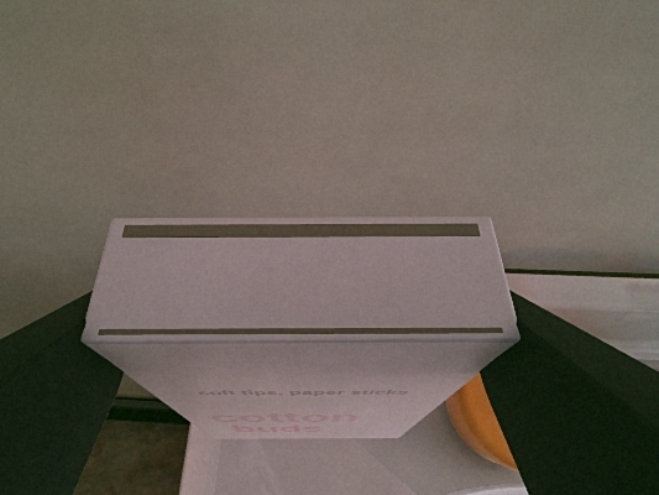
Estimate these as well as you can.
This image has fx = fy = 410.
- distance camera to the spot at pixel [493, 107]: 5.2 in
- the spot at pixel [592, 90] distance from lens: 5.0 in
- the spot at pixel [602, 437] z-depth: 2.0 in
- sensor-to-white box at pixel [412, 318] distance: 2.6 in
- the spot at pixel [360, 364] range from camera: 2.9 in
- the spot at pixel [365, 57] camera depth: 4.5 in
- the spot at pixel [48, 213] depth estimate: 7.5 in
